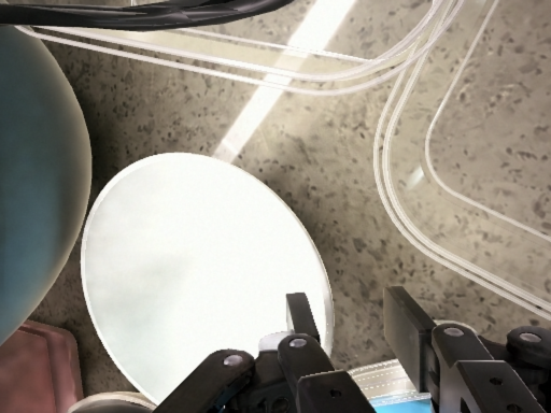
- i need the depth for point (53, 350)
- Roughly 0.323 metres.
- For this image, determine the depth of point (67, 95).
- Roughly 0.222 metres.
- Check which of point (209, 404) and point (342, 200) is farther from the camera.
- Point (342, 200).
- Measure how far point (28, 282) and point (116, 176) are from each other.
- Roughly 0.062 metres.
- What's the distance from my viewpoint to point (28, 282)?
- Roughly 0.192 metres.
